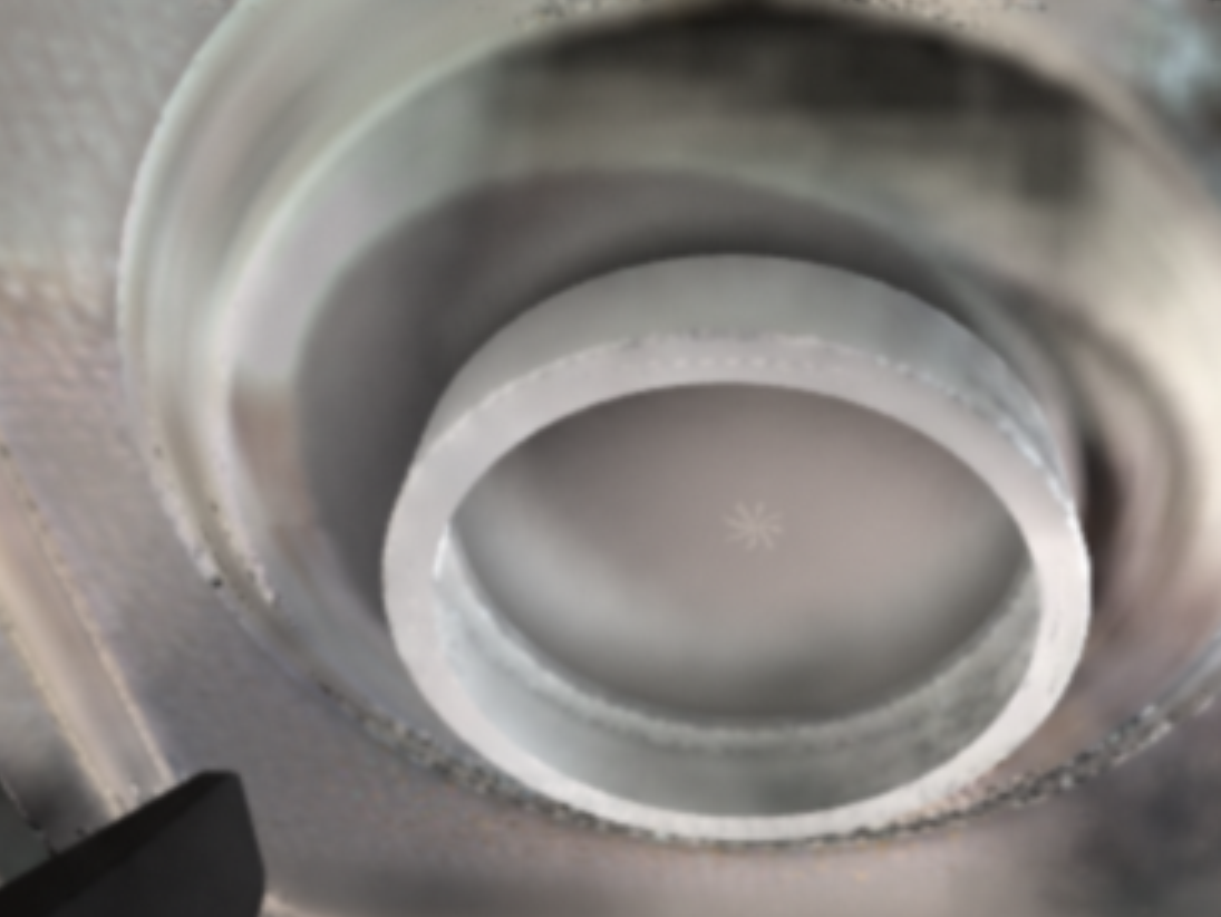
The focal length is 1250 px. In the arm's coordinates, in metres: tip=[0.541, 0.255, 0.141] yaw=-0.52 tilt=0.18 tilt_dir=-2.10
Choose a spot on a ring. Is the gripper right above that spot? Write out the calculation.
Ring: at (563, 366)
Where the gripper would land: (761, 517)
Gap right in the picture ≈ -0.017 m
Gap up in the picture ≈ 0.030 m
Picture right, in the arm's axes = (cos(yaw), sin(yaw)) = (cos(-0.52), sin(-0.52)) = (0.868, -0.497)
Picture up, in the arm's axes = (-sin(yaw), cos(yaw)) = (0.497, 0.868)
Move = gap right · picture right + gap up · picture up = -0.017 · (0.868, -0.497) + 0.030 · (0.497, 0.868) = (0.000, 0.034) m
New position = tip + move = (0.541, 0.255) + (0.000, 0.034) = (0.541, 0.289) m
Distance to move = √(0.000² + 0.034²) = 0.034 m
Lined up (within 0.02 m)? 0.034 ≥ 0.02, so no
